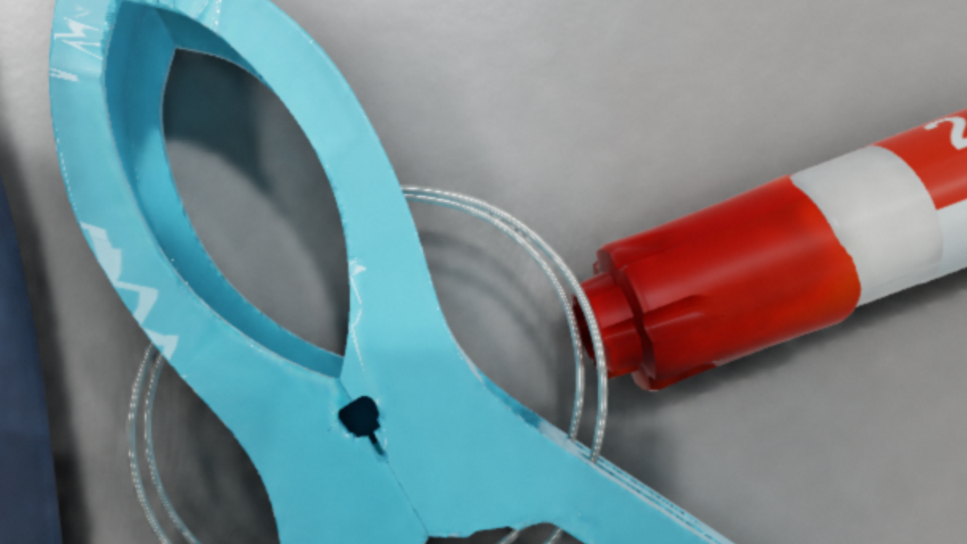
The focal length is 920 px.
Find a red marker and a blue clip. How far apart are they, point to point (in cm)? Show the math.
Red marker: at (908, 229), depth ≈ 10.2 cm
Blue clip: at (411, 444), depth ≈ 10.1 cm
Difference in the image plane ≈ 6.0 cm
Depth difference = 10.2 − 10.1 = 0.1 cm
Straight-line distance = √(difference in the image plane² + depth difference²) = √(6.0² + 0.1²) = 6.0 cm
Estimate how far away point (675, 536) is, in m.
0.101
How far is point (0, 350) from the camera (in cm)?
11.7
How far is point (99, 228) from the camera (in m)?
0.100
